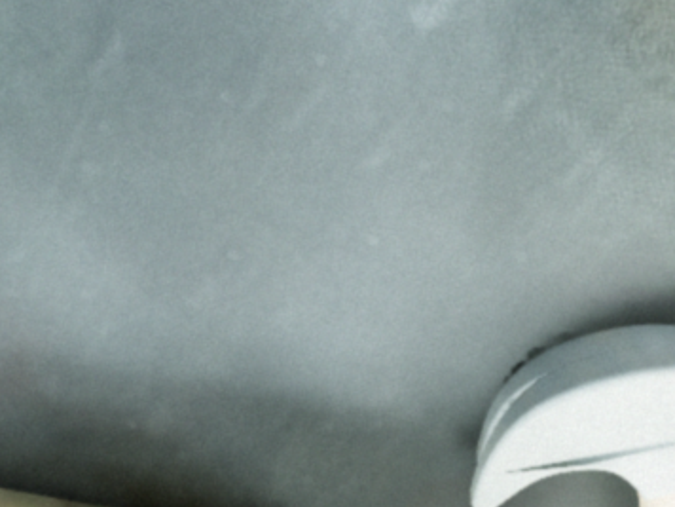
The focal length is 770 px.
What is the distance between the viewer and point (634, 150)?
0.160 meters

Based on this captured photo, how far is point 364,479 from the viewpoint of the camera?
0.627 feet

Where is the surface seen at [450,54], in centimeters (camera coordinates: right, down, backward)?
(2.4, -4.1, -16.2)

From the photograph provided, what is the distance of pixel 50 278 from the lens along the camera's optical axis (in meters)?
0.190

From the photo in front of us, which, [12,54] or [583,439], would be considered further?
[12,54]

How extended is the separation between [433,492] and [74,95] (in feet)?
0.415

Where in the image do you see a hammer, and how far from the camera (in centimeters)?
(649,413), 14.8 centimeters

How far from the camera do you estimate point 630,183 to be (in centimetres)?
16.2

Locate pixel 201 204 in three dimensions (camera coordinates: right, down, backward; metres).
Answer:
(-0.031, -0.011, -0.179)

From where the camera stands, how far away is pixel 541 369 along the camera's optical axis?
16.3 cm

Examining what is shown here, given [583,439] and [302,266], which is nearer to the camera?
[583,439]

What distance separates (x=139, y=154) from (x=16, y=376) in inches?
2.71

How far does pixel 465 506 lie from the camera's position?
0.619ft

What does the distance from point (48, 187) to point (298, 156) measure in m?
0.060

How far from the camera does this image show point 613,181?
16.3 cm

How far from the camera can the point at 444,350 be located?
0.179m

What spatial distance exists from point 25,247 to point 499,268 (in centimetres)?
11.3
